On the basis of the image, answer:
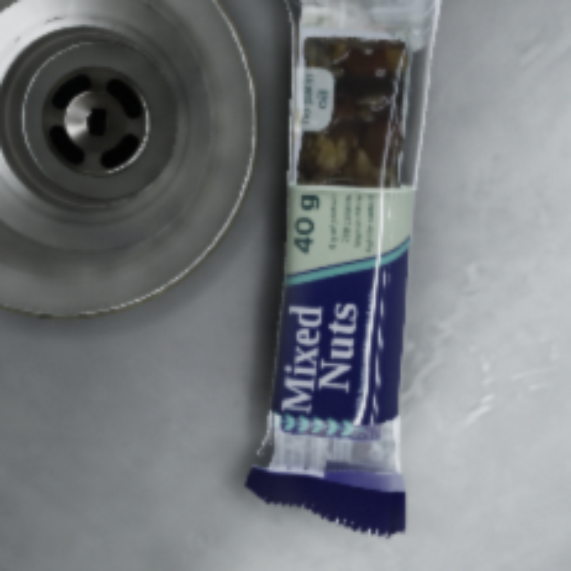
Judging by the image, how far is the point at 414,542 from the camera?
0.906 ft

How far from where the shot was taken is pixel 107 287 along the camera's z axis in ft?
0.897

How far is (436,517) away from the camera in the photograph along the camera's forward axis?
0.275 meters

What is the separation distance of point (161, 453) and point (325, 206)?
90mm

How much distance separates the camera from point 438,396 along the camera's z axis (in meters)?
0.269

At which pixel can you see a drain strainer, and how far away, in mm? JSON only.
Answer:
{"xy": [77, 112], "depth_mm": 315}

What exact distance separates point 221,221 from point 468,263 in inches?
2.83

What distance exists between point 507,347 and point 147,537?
0.395ft

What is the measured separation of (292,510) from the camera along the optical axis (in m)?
0.277

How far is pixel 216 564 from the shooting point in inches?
11.05

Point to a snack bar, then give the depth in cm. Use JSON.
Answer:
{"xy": [322, 367], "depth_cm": 25.1}

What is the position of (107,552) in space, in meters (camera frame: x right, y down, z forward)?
(-0.052, 0.079, 0.281)

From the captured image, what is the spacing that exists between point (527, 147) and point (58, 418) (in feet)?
0.514

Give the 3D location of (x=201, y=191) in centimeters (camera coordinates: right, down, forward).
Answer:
(-2.4, -2.7, 26.9)

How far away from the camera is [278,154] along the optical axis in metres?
0.261

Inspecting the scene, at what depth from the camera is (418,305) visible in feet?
0.869
